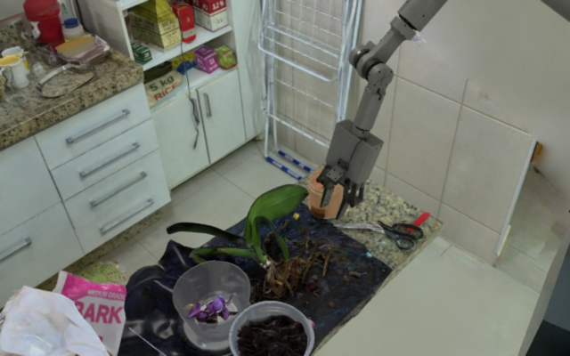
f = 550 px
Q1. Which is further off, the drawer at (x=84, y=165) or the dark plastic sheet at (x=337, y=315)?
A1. the drawer

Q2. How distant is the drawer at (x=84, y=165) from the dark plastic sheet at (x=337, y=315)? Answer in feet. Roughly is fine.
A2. 5 ft

